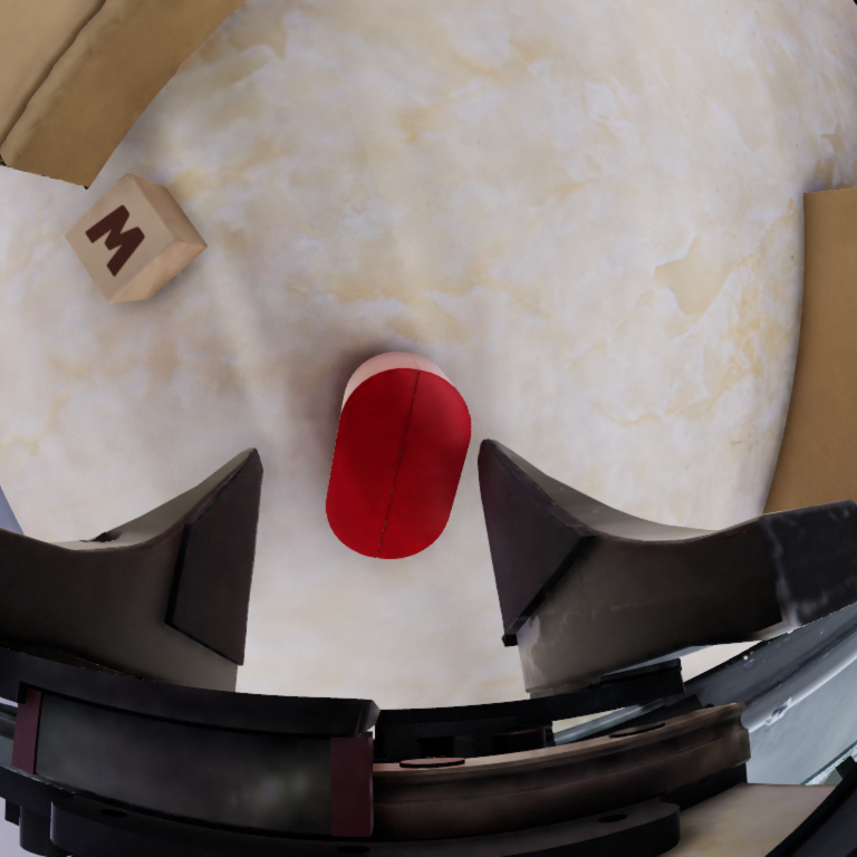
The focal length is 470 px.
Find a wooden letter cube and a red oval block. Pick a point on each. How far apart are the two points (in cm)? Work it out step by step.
Wooden letter cube: pixel (122, 231), depth ≈ 12.1 cm
Red oval block: pixel (382, 443), depth ≈ 13.9 cm
Offset in the image plane ≈ 10.2 cm
Depth offset = 13.9 − 12.1 = 1.8 cm
Distance = √(offset in the image plane² + depth offset²) = √(10.2² + 1.8²) = 10.4 cm
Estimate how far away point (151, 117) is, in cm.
13.6
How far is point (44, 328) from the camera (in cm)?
15.9
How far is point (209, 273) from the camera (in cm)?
15.5
